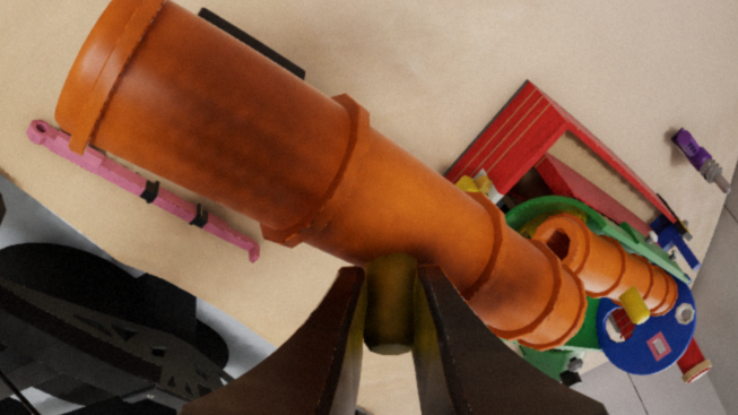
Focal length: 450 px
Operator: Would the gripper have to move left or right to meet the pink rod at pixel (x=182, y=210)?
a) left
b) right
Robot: a
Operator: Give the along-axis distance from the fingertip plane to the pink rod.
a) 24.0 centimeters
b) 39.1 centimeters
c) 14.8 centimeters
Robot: c
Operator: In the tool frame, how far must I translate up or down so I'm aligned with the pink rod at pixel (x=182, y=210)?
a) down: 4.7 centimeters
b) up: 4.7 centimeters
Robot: a
